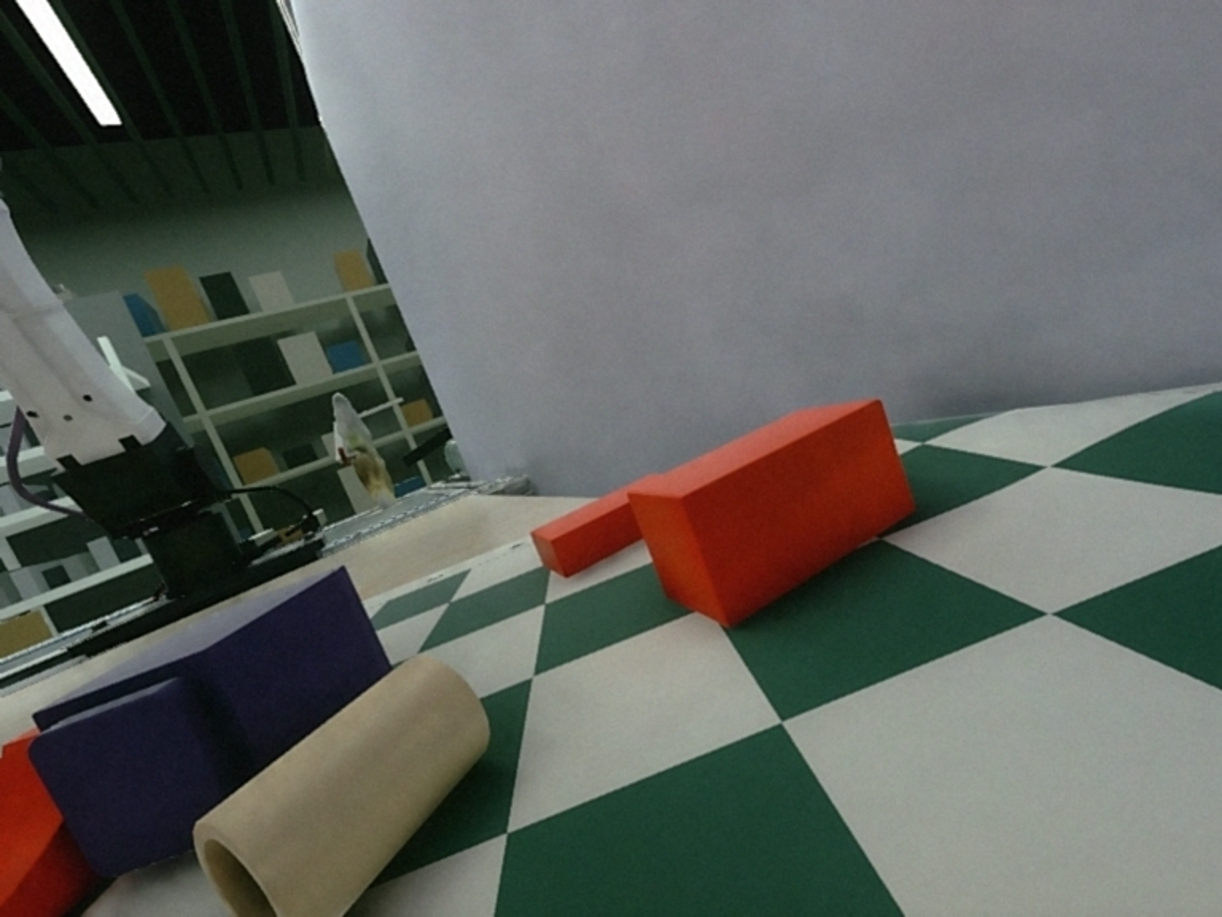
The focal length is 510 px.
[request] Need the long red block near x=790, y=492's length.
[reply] About 56 mm
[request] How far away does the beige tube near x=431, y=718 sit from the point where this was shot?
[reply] About 71 mm
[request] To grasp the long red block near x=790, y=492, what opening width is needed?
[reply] About 33 mm
